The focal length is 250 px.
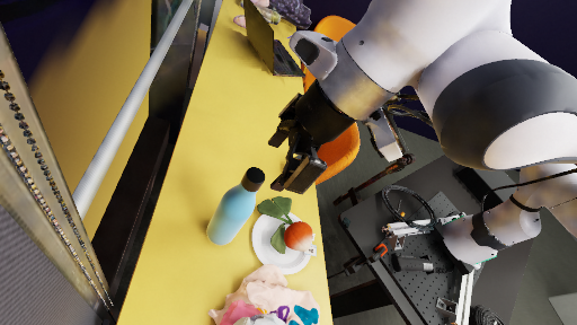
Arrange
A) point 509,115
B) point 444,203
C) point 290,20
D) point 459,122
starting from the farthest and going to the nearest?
point 290,20 → point 444,203 → point 459,122 → point 509,115

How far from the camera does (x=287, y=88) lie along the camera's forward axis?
1.134 metres

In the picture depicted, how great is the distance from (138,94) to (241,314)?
20.01 inches

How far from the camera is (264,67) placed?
1.154 metres

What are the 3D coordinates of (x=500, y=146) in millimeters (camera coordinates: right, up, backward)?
(168, 13, -196)

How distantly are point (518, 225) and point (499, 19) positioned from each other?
0.708 metres

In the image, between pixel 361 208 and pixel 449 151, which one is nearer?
pixel 449 151

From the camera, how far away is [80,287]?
0.362 m

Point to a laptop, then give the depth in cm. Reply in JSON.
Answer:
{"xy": [265, 42], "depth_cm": 105.8}

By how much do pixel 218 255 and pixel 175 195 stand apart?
0.604 feet

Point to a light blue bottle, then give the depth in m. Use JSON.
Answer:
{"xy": [232, 205], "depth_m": 0.475}

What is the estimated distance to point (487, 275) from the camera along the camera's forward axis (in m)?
0.964

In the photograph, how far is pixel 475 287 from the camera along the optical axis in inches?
35.25

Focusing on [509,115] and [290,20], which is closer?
[509,115]

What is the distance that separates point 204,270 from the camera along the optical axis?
0.554m

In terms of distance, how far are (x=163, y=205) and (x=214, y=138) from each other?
0.268 metres

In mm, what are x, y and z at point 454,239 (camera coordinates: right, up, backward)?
(552, -256, -825)

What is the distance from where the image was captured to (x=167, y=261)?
53.3 centimetres

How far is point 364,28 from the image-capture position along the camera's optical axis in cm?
24.4
